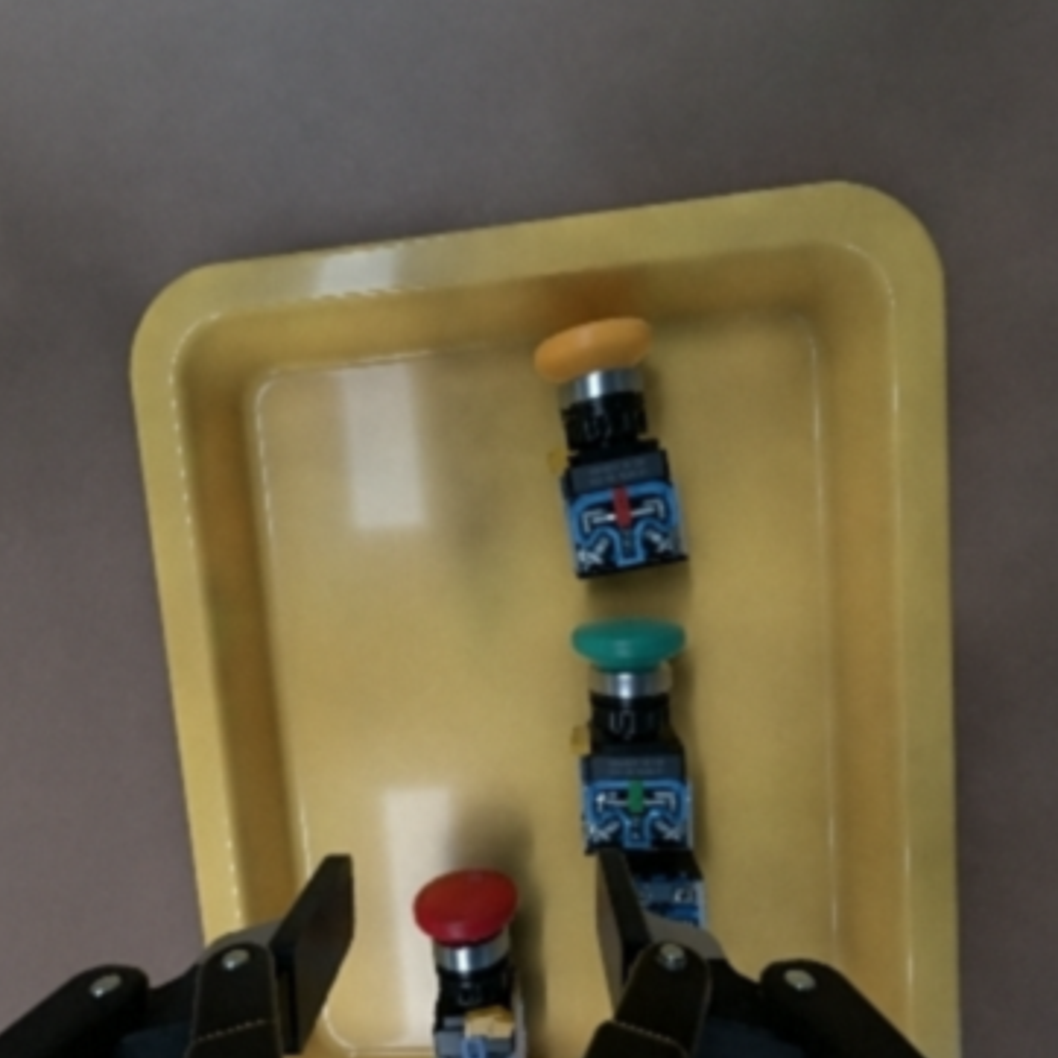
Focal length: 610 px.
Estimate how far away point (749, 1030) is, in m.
0.092
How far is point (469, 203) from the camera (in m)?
0.221
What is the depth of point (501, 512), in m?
0.227
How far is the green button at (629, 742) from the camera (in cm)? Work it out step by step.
Real size ≈ 8.1 cm
Endpoints: (625, 617), (634, 855)
Size in the image = √((634 - 625)² + (855 - 617)²) = 238 px
Distance = focal length · real size / size in the image = 610 · 8.1 / 238 = 20.8 cm
